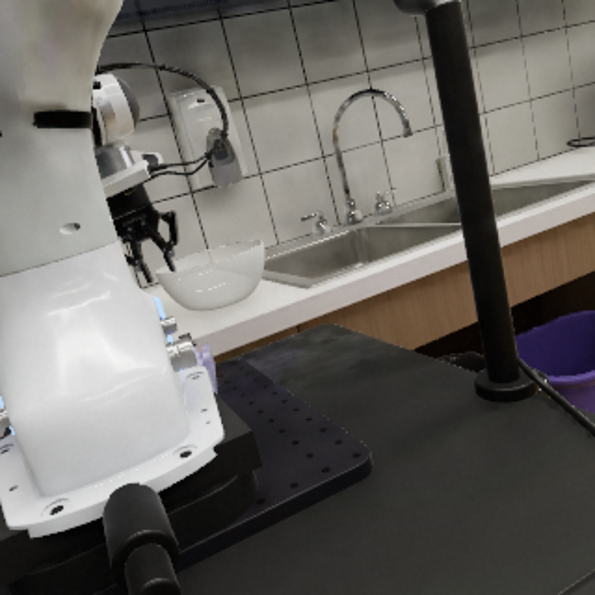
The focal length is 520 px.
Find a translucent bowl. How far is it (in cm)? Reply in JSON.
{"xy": [225, 283], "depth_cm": 85.7}
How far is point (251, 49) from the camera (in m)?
1.39
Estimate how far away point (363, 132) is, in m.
1.54
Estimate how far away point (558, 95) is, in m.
1.80
